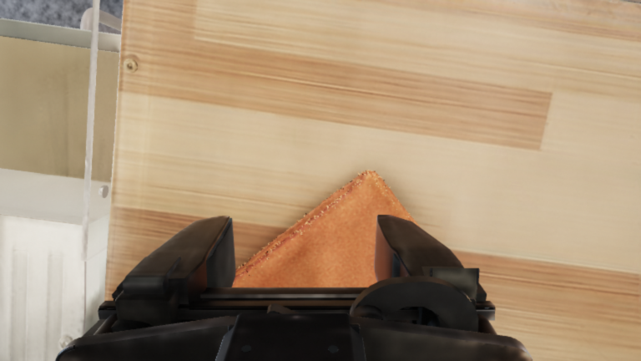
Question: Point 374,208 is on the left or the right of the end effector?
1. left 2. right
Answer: 2.

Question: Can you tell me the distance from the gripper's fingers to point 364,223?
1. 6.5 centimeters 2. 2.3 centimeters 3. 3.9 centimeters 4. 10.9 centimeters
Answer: 1.

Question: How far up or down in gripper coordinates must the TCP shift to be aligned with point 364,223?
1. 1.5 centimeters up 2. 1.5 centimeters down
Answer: 2.

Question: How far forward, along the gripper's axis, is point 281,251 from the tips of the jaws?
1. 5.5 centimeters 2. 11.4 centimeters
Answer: 1.

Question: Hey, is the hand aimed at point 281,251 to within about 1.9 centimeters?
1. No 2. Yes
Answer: 1.

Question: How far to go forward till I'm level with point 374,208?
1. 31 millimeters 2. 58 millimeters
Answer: 2.

